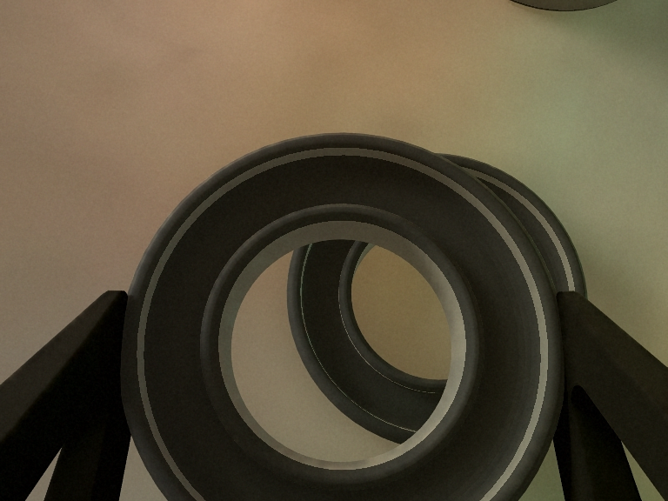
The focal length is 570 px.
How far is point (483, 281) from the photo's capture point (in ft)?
0.332

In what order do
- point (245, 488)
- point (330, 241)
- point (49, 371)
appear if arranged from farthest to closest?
point (330, 241), point (245, 488), point (49, 371)

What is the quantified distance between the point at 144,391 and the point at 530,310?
0.217 feet

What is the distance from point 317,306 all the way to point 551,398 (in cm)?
6.6

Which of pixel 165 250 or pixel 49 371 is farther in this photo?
pixel 165 250

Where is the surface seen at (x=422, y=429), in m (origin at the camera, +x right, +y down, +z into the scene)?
(0.016, 0.032, 0.102)

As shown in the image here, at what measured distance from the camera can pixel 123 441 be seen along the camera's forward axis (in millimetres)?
93

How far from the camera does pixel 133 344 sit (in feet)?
0.302

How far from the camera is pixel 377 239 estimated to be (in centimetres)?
10.9

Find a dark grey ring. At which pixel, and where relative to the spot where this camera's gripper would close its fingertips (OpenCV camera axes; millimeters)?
(488, 434), offset (24, 20, -4)

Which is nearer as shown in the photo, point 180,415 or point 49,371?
point 49,371

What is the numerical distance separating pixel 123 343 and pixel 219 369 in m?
0.016

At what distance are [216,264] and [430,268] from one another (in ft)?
0.128

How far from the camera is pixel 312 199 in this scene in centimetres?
10.5

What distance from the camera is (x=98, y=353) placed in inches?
3.27

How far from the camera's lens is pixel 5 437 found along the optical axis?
0.202 ft

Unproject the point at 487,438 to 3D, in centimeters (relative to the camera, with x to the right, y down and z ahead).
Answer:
(2.5, 3.1, 9.4)

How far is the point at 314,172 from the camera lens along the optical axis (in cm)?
10.6
